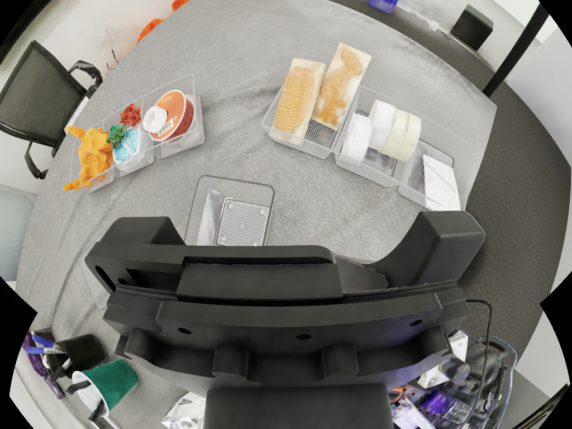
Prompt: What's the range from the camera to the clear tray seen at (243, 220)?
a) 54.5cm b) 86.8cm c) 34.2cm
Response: c

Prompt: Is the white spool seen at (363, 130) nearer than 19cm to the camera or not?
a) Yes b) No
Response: b

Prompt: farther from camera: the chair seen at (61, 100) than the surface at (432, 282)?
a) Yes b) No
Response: a

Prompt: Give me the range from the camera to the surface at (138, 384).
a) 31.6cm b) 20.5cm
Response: a

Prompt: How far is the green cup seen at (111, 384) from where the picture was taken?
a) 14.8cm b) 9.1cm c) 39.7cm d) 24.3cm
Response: d

